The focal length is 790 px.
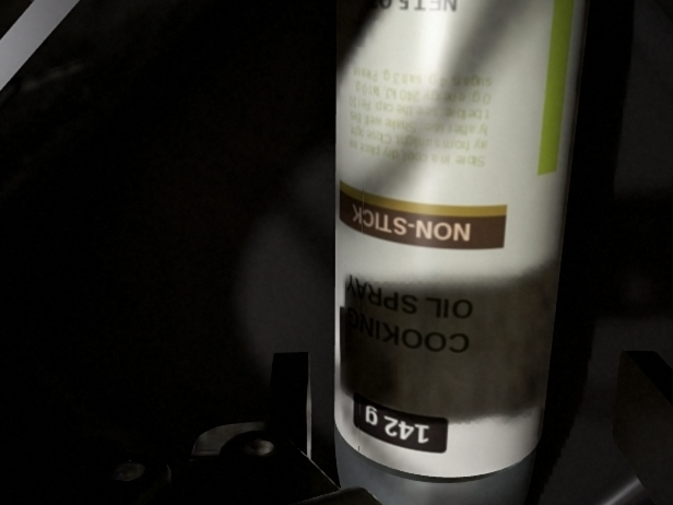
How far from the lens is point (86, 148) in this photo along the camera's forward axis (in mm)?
195

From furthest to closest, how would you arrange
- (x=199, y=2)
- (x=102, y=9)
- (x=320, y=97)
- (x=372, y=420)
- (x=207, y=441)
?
(x=320, y=97)
(x=372, y=420)
(x=199, y=2)
(x=207, y=441)
(x=102, y=9)

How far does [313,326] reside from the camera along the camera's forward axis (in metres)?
0.224

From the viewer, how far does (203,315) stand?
222 mm

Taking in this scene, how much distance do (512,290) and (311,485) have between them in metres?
0.072

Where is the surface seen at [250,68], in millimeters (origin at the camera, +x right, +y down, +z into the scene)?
(-22, -46, 200)

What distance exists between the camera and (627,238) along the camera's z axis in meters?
0.217

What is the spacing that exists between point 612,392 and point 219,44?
15.0 cm

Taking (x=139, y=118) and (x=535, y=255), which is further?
(x=139, y=118)

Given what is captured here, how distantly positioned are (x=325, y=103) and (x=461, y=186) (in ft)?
0.201

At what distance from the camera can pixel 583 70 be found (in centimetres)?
20.1

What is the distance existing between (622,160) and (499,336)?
0.073 meters

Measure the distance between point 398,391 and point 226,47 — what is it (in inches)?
3.70

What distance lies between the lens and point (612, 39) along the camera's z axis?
198 millimetres

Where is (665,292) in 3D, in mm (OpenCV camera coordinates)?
(94, 11, 222)

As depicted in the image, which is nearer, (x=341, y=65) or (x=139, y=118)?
(x=341, y=65)

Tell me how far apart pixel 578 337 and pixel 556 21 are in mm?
108

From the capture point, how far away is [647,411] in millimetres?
150

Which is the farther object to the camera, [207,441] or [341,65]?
[341,65]

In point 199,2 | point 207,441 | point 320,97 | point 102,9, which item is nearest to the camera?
point 102,9

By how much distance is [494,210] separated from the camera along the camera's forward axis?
156mm

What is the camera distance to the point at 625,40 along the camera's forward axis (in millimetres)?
198

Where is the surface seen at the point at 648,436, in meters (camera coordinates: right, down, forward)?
(0.060, 0.035, 0.150)
